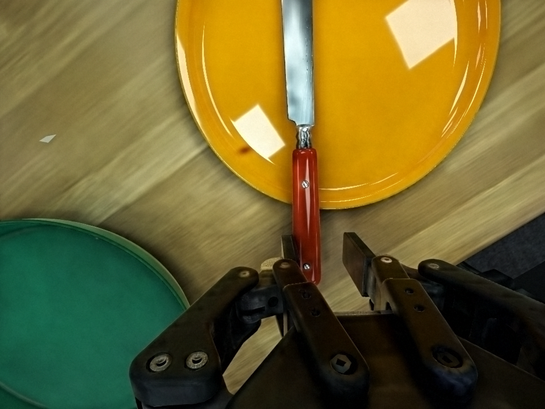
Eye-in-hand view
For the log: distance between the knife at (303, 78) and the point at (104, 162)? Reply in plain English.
Best guess: 13.2 centimeters.

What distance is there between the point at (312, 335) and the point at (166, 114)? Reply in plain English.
Around 14.5 centimeters.

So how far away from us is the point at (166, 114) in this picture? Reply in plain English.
I'd say 15.3 centimeters.

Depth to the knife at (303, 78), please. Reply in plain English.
It's 13.9 centimeters away.

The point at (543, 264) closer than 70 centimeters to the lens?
No.

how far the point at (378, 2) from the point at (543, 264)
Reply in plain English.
About 142.4 centimeters.

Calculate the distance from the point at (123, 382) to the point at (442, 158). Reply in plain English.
About 28.3 centimeters, straight-line.

